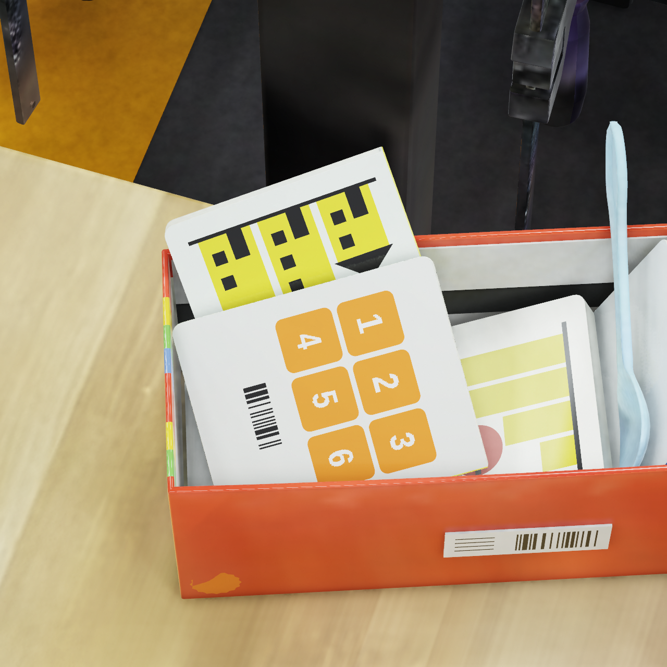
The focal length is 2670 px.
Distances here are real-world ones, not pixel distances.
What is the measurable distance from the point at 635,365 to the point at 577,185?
0.987m

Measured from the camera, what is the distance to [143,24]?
2.086 meters

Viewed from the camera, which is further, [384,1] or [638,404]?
[384,1]

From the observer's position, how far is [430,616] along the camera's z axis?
3.462 ft

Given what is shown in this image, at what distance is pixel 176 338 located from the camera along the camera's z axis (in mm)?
1018

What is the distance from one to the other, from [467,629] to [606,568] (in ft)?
0.197

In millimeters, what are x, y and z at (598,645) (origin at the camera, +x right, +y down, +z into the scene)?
(104, 122, 1049)

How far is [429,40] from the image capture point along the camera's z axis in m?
1.475

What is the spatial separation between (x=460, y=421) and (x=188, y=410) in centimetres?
11.7

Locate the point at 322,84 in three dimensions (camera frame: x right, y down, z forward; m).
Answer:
(-0.006, -0.139, 1.489)

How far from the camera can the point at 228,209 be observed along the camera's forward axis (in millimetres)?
1015

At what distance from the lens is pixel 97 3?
2.096m

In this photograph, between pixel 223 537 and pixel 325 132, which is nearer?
pixel 223 537

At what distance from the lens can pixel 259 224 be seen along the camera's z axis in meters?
1.016

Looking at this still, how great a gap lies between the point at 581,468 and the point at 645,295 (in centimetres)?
7.2

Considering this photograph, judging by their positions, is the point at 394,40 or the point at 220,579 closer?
the point at 220,579

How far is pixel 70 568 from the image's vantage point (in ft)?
3.498

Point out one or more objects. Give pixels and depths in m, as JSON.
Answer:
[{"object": "light blue spoon", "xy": [635, 442], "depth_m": 1.021}]
